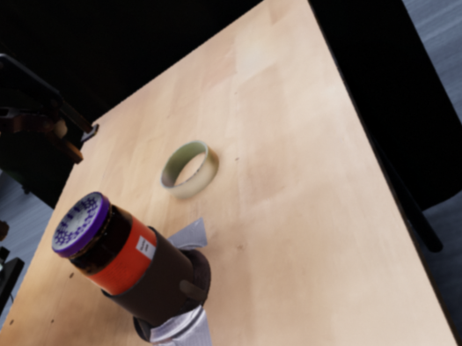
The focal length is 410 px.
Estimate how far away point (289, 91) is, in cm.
54.2
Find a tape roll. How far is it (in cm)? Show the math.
Location: (213, 165)
Edges: (169, 193), (210, 147)
Apparent span = sqrt((210 - 169)**2 + (193 - 147)**2) = 62 px
True span ~ 8.1 cm
Distance = focal length * true span / apparent span = 410 * 8.1 / 62 = 53.6 cm
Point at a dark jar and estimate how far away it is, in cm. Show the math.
Location: (115, 268)
Edges: (92, 281), (139, 220)
Apparent span = sqrt((139 - 92)**2 + (281 - 220)**2) = 77 px
True span ~ 6.9 cm
Distance = focal length * true span / apparent span = 410 * 6.9 / 77 = 36.7 cm
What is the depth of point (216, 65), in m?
0.766
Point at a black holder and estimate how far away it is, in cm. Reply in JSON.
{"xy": [160, 299], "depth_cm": 38.2}
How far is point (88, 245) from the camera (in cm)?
34.8
